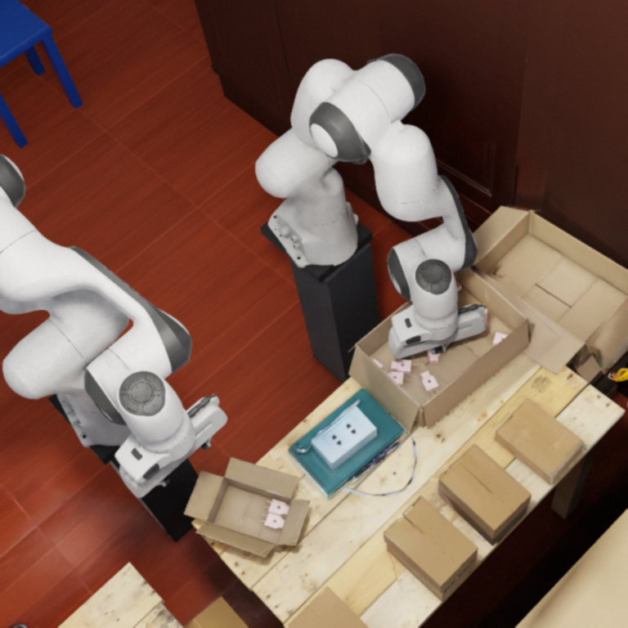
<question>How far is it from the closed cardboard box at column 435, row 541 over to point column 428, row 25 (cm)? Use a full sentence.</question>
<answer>Taking depth into account, the closed cardboard box at column 435, row 541 and point column 428, row 25 are 107 cm apart.</answer>
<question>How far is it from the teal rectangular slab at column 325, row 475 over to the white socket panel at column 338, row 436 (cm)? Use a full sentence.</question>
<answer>Taking depth into account, the teal rectangular slab at column 325, row 475 and the white socket panel at column 338, row 436 are 8 cm apart.</answer>
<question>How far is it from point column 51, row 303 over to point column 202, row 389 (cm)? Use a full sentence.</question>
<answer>Taking depth into account, point column 51, row 303 and point column 202, row 389 are 107 cm apart.</answer>
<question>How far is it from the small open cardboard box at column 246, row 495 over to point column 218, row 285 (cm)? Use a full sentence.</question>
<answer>Taking depth into account, the small open cardboard box at column 246, row 495 and point column 218, row 285 are 106 cm apart.</answer>
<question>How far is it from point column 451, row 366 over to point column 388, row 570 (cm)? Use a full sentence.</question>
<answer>Taking depth into account, point column 451, row 366 and point column 388, row 570 are 46 cm apart.</answer>
